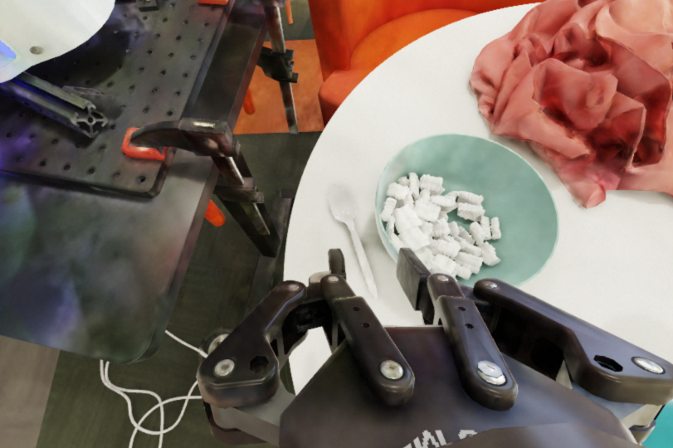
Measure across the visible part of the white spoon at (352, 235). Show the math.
True size ≈ 14.1 cm
Endpoints: (335, 184), (372, 295)
Apparent size = √((372 - 335)² + (295 - 184)²) = 117 px
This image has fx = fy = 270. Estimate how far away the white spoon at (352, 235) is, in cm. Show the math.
Depth = focal length · true size / apparent size = 270 · 14.1 / 117 = 32.5 cm
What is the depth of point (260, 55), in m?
0.369
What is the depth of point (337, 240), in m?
0.323
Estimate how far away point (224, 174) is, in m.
0.285
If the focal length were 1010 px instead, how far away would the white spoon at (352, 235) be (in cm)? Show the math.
Depth = focal length · true size / apparent size = 1010 · 14.1 / 117 = 121.7 cm
